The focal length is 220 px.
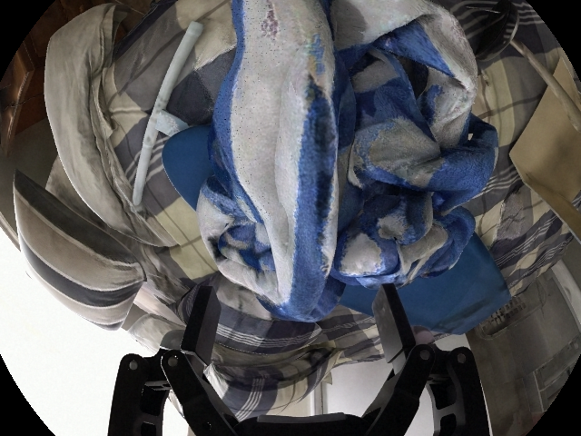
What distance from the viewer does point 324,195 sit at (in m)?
0.15

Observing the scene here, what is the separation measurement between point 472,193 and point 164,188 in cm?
44.8

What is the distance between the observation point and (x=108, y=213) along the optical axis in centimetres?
33.5

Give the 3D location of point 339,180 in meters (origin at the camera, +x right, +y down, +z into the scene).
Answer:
(0.040, -0.031, 0.176)

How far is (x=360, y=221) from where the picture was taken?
21.3 cm

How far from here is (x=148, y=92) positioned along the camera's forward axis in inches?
9.69

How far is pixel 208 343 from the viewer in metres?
0.09

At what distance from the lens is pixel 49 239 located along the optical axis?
266mm

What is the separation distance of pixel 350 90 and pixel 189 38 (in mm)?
237

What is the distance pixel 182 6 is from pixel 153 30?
5.6cm

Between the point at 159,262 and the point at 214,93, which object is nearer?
the point at 214,93

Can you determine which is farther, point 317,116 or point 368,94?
point 368,94

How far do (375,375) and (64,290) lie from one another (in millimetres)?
1412

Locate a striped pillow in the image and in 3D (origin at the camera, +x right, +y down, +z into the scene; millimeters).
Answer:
(50,246), at (-512, 61, 266)

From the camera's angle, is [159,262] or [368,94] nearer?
[368,94]

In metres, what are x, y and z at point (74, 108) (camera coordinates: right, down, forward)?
(-0.364, -0.184, 0.211)

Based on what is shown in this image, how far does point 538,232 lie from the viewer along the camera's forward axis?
409 mm

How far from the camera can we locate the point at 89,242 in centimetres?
31.2
